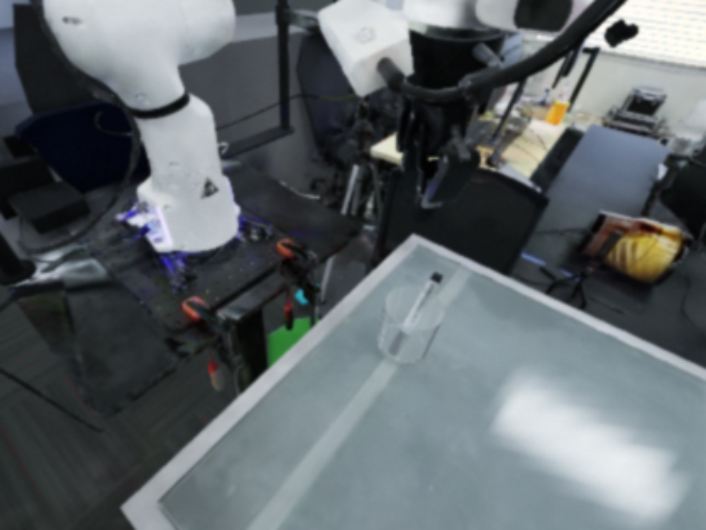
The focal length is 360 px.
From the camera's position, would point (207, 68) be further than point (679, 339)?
Yes

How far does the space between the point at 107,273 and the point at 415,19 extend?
0.63 meters

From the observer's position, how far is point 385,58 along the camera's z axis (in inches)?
8.59

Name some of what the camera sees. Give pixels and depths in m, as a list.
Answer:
- clear cup (417, 344): 0.494 m

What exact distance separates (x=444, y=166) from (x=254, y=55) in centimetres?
170.4

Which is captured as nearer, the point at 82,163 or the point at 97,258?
the point at 97,258

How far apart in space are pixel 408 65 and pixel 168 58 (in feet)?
1.17

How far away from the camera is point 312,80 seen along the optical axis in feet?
6.41

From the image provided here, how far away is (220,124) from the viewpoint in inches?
68.98

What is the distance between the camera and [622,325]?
1391mm

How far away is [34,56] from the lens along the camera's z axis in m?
0.64

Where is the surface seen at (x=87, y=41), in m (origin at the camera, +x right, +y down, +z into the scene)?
(-0.282, -0.236, 0.354)

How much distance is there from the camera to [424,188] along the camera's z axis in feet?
1.16

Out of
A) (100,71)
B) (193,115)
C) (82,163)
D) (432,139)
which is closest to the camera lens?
(432,139)

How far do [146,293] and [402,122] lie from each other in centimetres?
48.7

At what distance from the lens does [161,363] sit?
0.49 m

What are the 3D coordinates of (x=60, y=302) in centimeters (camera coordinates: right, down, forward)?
(-49.5, 6.2, 55.0)

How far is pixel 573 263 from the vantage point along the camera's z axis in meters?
1.65
